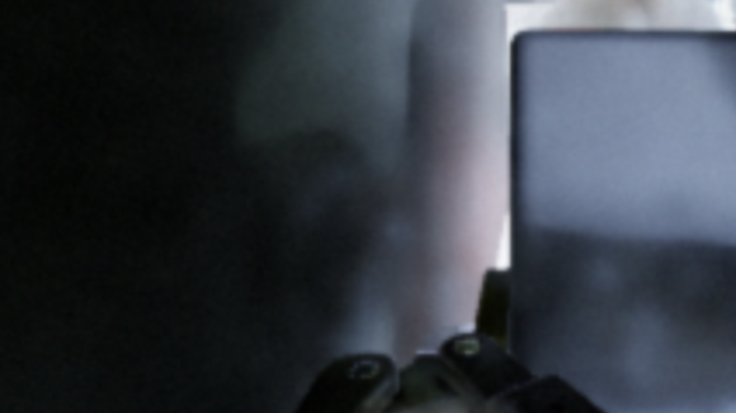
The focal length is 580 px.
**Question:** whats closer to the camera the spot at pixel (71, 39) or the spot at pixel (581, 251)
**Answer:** The spot at pixel (71, 39)

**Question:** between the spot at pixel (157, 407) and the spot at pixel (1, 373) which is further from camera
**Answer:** The spot at pixel (157, 407)

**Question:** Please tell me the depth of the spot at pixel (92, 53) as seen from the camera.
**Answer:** Around 8.8 centimeters

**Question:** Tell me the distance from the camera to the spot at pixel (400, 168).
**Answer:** Around 18.3 centimeters

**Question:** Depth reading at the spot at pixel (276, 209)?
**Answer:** Around 12.6 centimeters

